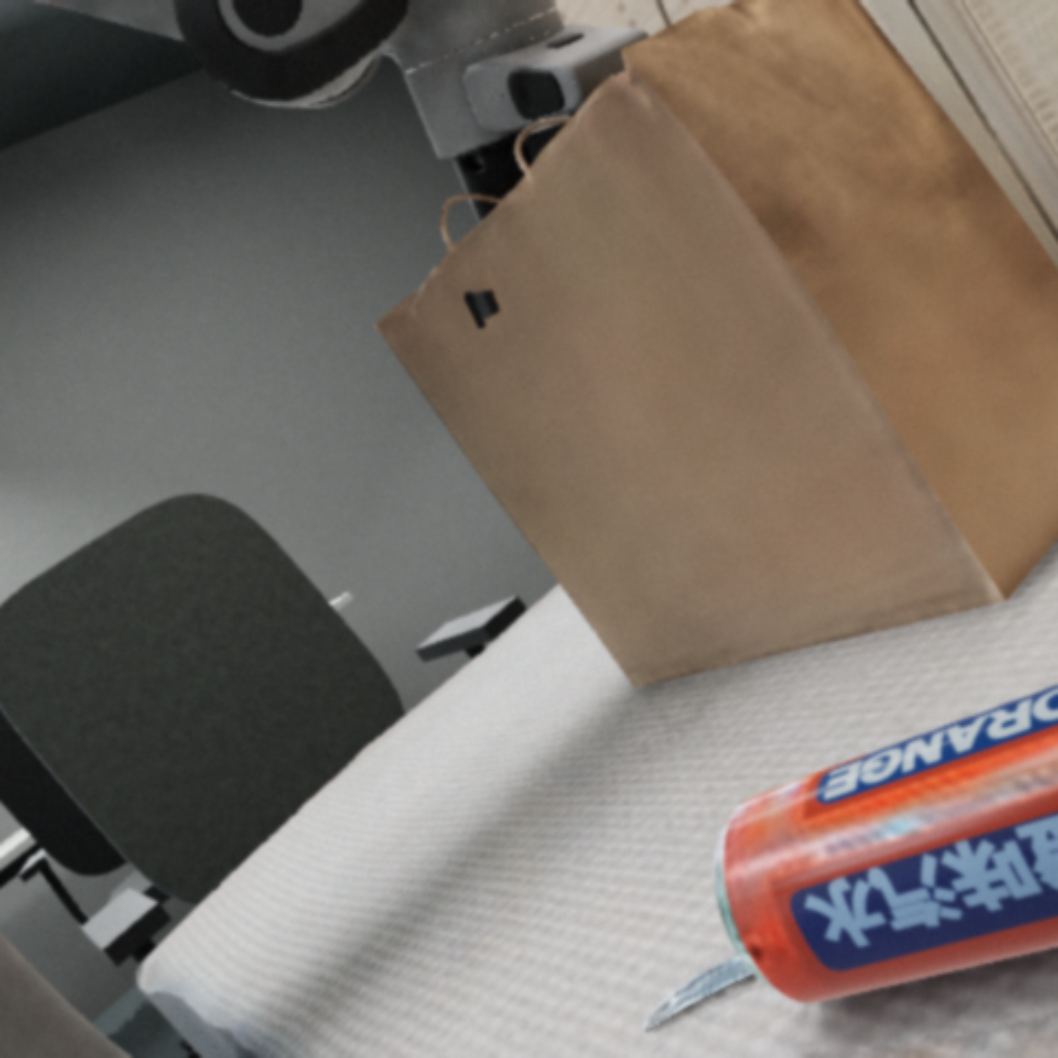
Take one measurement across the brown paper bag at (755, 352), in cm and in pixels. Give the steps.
Physical size ≈ 26.9 cm
Opposite edges: (578, 110), (948, 614)
Apparent size = √((948 − 578)² + (614 − 110)²) = 625 px
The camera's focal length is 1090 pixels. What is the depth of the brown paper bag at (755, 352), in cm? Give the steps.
Depth = focal length × physical size ÷ apparent size = 1090 × 26.9 ÷ 625 = 46.9 cm
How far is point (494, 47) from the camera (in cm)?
53.5
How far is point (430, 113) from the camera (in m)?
0.564
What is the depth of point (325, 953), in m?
0.608
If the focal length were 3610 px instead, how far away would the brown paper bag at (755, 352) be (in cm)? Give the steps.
Depth = focal length × physical size ÷ apparent size = 3610 × 26.9 ÷ 625 = 155.4 cm
